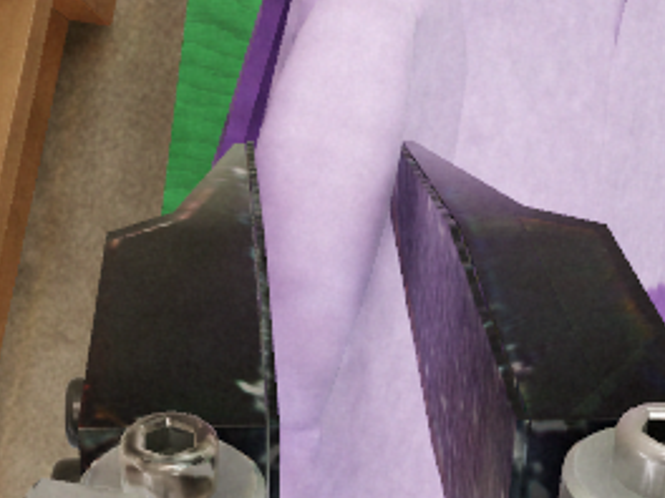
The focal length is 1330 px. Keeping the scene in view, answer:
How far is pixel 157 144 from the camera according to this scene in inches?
17.93

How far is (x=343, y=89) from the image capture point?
0.121 m

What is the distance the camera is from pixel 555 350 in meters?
0.085

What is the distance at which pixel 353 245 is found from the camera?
0.394 ft

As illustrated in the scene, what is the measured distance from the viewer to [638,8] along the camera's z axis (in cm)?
19.0

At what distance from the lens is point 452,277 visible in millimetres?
100

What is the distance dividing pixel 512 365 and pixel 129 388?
0.078ft

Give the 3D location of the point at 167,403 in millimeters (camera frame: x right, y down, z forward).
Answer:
(-10, 9, 79)

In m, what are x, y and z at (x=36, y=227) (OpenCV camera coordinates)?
(-0.103, -0.008, 0.458)

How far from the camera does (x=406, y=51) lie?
0.423 feet

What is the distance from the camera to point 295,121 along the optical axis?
12.0cm

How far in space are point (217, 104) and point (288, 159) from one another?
0.245m

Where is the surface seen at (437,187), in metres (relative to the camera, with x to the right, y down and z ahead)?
(0.009, -0.005, 0.113)

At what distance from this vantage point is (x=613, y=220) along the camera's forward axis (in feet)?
0.637
